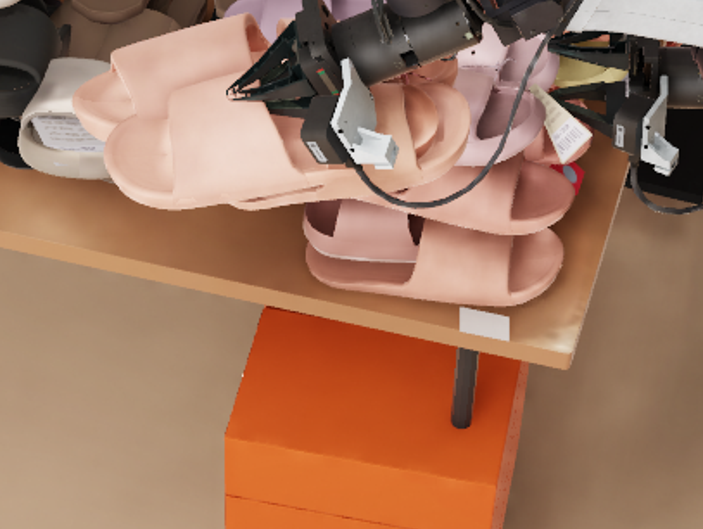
Query: which is nearer, point (180, 99) or point (45, 384)
Result: Point (180, 99)
Query: How far is point (45, 384) to point (180, 99)?
Result: 1.34 m
Query: nearer the camera? point (178, 341) or point (515, 261)
Result: Point (515, 261)
Query: For this image, determine the depth of point (56, 42).
Result: 2.27 m
